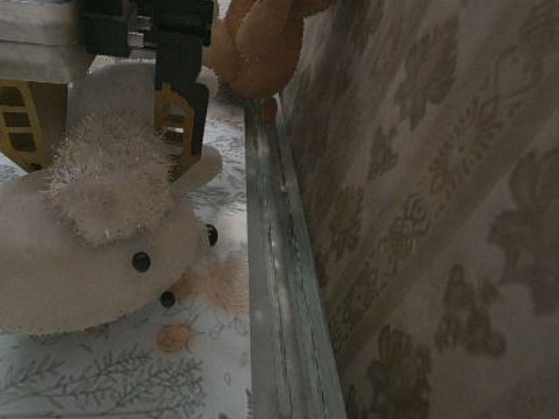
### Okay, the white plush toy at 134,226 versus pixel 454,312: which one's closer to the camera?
the white plush toy at 134,226

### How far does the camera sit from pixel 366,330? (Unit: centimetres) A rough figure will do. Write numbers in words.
twenty-eight centimetres

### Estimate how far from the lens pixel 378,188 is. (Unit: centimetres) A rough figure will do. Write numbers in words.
twenty-nine centimetres

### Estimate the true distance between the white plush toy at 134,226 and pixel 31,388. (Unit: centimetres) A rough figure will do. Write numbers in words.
ten centimetres

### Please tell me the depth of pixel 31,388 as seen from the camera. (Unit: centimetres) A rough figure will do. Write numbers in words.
nineteen centimetres

